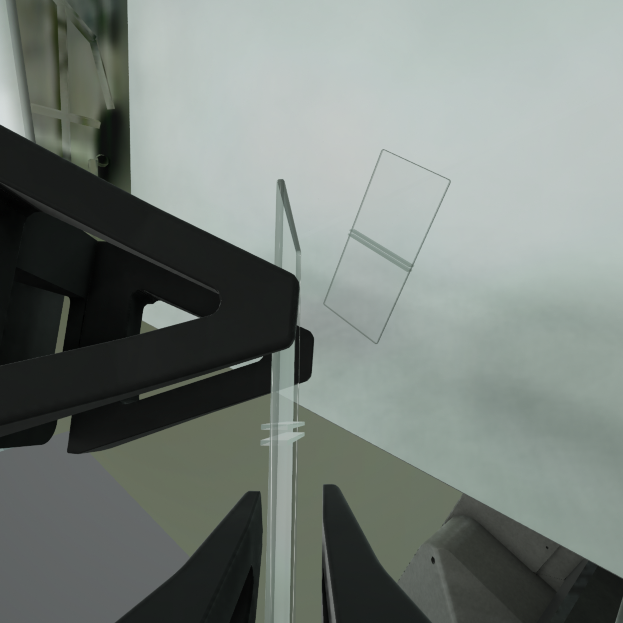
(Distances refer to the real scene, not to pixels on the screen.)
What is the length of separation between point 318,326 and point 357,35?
0.187 m

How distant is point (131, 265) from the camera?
16.2 centimetres

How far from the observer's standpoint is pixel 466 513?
0.873 m

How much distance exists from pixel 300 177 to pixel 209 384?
0.232 meters

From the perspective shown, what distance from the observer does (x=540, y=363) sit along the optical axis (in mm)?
253

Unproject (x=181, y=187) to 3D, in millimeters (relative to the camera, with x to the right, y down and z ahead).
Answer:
(-119, -113, 459)

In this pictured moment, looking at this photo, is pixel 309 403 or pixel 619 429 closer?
pixel 619 429

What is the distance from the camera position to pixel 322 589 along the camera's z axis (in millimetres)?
94

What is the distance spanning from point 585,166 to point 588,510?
0.165m

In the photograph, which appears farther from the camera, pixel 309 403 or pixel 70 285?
pixel 309 403

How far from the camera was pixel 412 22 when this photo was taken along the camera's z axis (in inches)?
10.80

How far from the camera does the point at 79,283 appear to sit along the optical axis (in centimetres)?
15.7

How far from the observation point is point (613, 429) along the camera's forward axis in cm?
23.3

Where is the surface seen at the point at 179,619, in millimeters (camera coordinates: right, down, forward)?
(-17, 39, 63)

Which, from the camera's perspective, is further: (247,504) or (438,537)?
(438,537)

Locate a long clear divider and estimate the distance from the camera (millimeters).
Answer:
(285, 403), 126 millimeters

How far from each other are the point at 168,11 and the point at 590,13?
0.349 m

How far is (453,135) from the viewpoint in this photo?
0.267m
